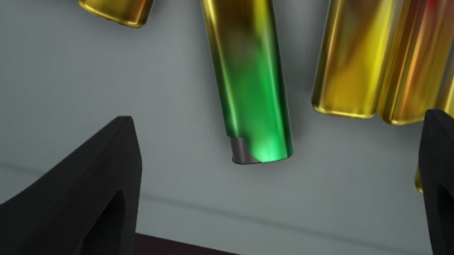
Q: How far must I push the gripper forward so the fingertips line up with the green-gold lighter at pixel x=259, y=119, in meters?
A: 0.050 meters
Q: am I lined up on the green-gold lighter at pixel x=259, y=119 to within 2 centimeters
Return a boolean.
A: false
